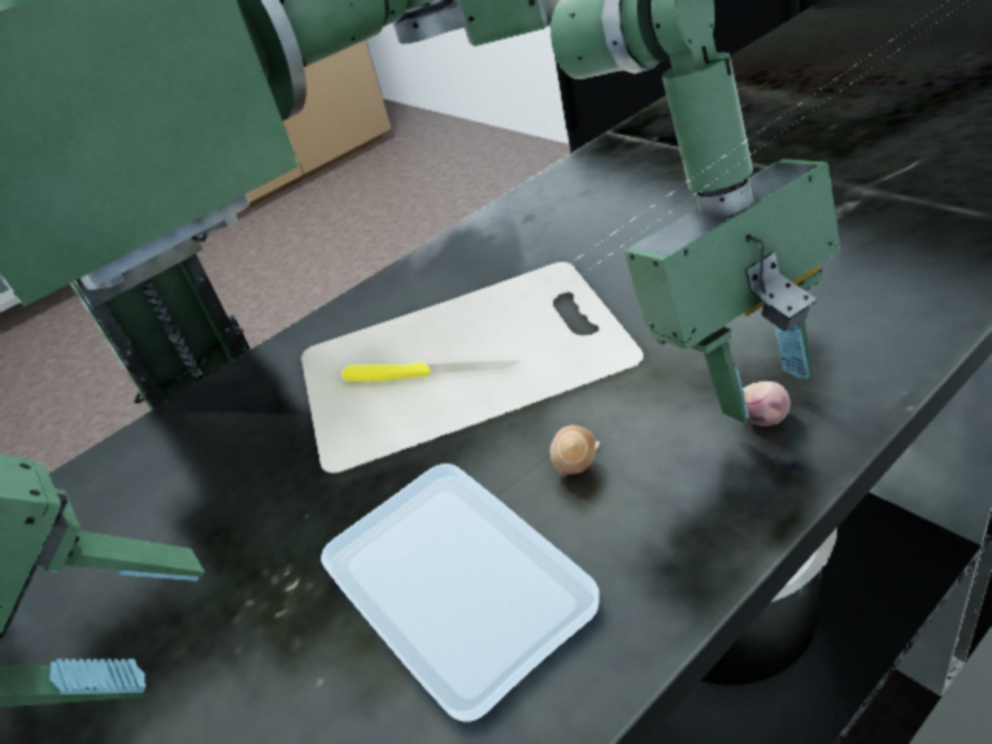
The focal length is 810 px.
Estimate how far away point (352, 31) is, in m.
0.80
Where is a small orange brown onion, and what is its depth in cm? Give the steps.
Position in the image: (572, 454)
Opposite edges: (572, 424), (572, 473)
Apparent size = 473 - 424 = 49 px
Physical size ≈ 3.9 cm
Distance from the camera = focal length · physical size / apparent size = 810 · 3.9 / 49 = 64.5 cm
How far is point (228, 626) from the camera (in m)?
0.60
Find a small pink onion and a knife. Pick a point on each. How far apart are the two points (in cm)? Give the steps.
Small pink onion: pixel (775, 400), depth ≈ 62.6 cm
Knife: pixel (349, 372), depth ≈ 79.8 cm
Difference across the image ≈ 36.4 cm
Depth difference = 79.8 - 62.6 = 17.2 cm
Straight-line distance = √(difference across the image² + depth difference²) = √(36.4² + 17.2²) = 40.3 cm
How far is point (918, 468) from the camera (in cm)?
100.6
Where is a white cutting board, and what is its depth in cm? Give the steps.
Position in the image: (414, 403)
Opposite edges: (311, 414), (610, 312)
Apparent size = √((610 - 311)² + (414 - 312)²) = 316 px
Physical size ≈ 30.9 cm
Distance from the camera = focal length · physical size / apparent size = 810 · 30.9 / 316 = 79.2 cm
